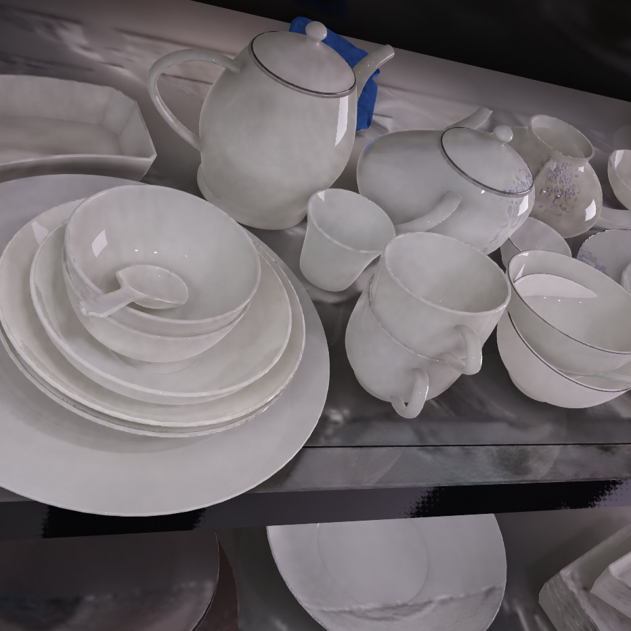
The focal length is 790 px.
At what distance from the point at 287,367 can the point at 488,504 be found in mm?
206

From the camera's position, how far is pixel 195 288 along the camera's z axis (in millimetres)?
501

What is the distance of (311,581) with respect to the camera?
0.847m

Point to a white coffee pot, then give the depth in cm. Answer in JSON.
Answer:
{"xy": [265, 144], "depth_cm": 58.9}

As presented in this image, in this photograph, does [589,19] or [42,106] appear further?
[589,19]

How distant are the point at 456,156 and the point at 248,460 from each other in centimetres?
31.2

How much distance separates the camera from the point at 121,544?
68.3 centimetres

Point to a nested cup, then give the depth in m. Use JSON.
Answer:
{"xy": [446, 287], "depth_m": 0.573}

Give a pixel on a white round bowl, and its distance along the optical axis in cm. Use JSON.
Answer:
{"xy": [526, 359], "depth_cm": 58.0}

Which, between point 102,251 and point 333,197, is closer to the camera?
point 102,251

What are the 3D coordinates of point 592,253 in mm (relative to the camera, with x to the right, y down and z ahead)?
(270, -60, 769)

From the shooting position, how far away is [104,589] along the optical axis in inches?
25.66

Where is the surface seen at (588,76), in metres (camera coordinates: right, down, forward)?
(0.383, -0.335, 1.107)

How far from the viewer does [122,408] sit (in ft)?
1.476

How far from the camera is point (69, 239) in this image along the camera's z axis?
0.431m

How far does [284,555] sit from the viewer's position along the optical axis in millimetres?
840

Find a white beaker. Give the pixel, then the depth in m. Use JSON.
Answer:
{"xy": [349, 228], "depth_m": 0.647}

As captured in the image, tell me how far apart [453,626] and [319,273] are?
462 millimetres

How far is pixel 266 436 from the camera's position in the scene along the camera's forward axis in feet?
1.592

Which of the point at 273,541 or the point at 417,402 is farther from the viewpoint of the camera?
the point at 273,541

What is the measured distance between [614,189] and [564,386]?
0.429m
